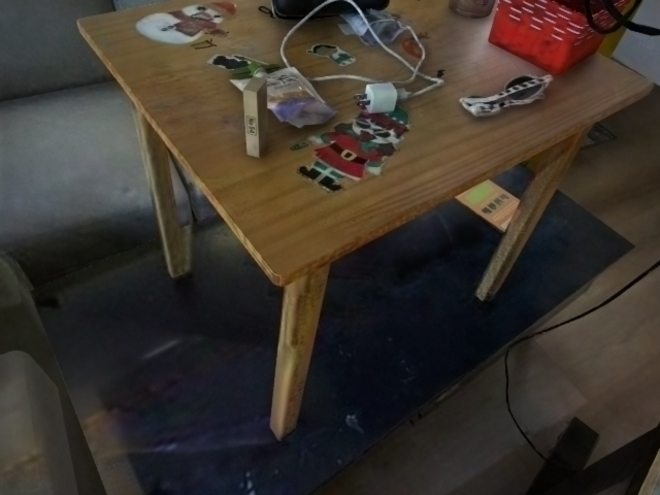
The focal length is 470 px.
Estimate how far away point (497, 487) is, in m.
1.178
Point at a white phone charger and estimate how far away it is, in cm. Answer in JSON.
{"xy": [380, 95], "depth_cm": 52.5}
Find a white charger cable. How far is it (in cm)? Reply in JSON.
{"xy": [440, 81], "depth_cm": 56.3}
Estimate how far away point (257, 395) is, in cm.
86.8
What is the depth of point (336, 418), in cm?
85.3
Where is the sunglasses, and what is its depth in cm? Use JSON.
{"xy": [524, 85], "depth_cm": 56.6}
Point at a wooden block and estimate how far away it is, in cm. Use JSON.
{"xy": [255, 122], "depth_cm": 44.6}
